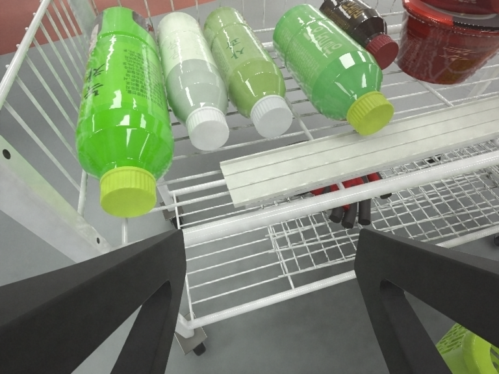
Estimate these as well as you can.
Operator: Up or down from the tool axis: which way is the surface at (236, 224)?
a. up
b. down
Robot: b.
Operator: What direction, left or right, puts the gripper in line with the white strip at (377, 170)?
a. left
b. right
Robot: b.
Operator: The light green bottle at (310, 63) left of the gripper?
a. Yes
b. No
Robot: b.
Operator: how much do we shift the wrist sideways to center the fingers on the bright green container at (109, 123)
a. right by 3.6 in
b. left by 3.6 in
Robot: b.
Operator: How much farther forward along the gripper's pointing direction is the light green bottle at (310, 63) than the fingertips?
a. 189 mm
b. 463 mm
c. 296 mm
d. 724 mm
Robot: a.
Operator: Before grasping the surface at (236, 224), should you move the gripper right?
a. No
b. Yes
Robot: a.
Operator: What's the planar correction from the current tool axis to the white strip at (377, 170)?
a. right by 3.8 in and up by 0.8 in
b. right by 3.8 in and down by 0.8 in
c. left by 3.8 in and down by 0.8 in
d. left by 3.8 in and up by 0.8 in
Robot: b.
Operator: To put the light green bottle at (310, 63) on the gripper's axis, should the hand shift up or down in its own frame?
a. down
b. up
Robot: b.
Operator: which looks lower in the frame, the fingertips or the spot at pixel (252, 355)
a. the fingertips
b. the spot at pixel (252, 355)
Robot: b.
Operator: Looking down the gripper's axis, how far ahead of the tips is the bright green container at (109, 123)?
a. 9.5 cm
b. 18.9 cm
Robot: a.
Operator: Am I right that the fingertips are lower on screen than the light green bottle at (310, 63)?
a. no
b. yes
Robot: b.
